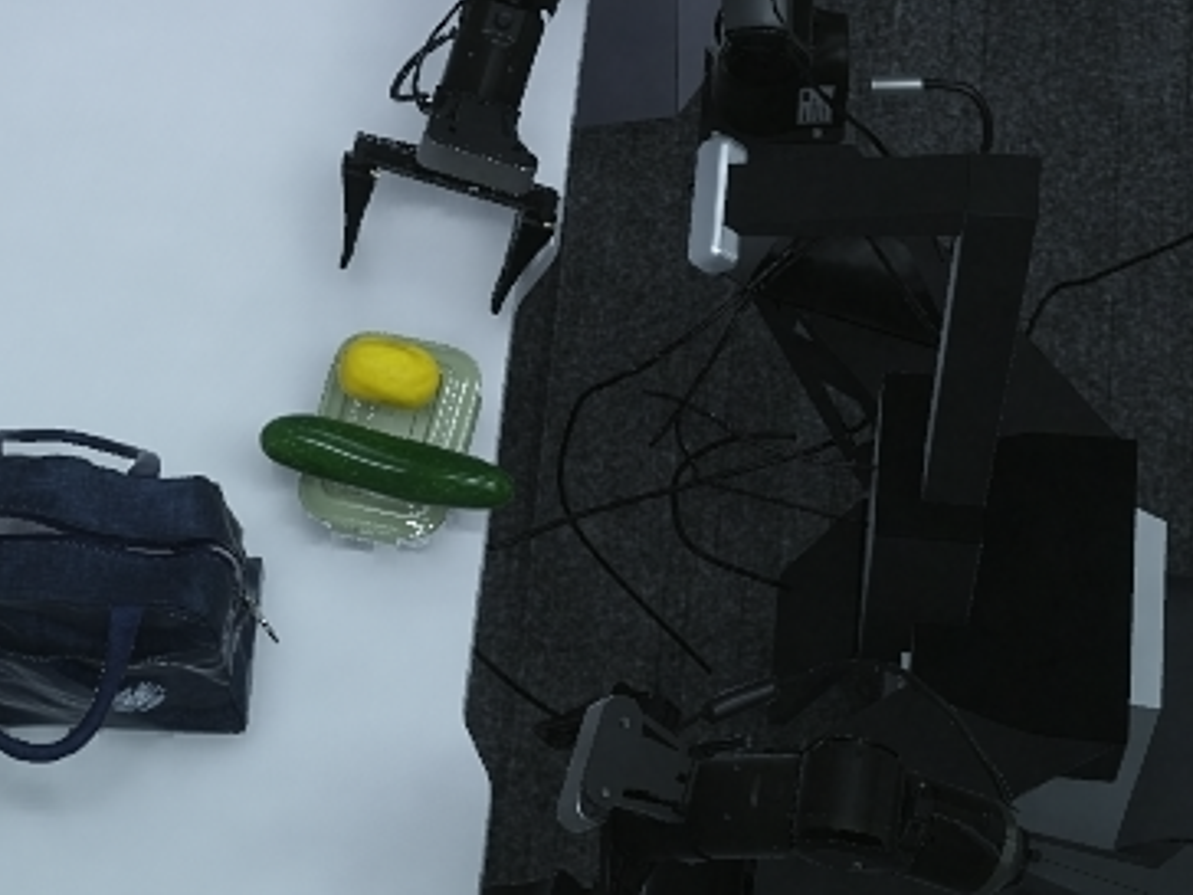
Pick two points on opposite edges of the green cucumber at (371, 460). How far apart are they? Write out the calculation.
Actual size ~ 17.2 cm
Edge pixels: (262, 432), (513, 498)
Size in the image = sqrt((513 - 262)**2 + (498 - 432)**2) = 260 px
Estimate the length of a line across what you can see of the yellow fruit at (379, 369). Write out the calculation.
Actual size ~ 6.8 cm
Edge pixels: (341, 360), (439, 385)
Size in the image = sqrt((439 - 341)**2 + (385 - 360)**2) = 101 px
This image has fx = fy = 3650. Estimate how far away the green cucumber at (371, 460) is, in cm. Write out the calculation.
Distance from the camera = focal length * actual size / size in the image = 3650 * 17.2 / 260 = 241.5 cm
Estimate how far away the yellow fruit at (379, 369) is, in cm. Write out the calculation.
Distance from the camera = focal length * actual size / size in the image = 3650 * 6.8 / 101 = 245.7 cm
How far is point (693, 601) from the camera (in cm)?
319.3
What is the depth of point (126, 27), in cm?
270.0
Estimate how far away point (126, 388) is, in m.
2.572
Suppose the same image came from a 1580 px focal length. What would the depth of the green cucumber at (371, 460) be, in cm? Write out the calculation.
Distance from the camera = focal length * actual size / size in the image = 1580 * 17.2 / 260 = 104.5 cm
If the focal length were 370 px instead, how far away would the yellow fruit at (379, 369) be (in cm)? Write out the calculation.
Distance from the camera = focal length * actual size / size in the image = 370 * 6.8 / 101 = 24.9 cm
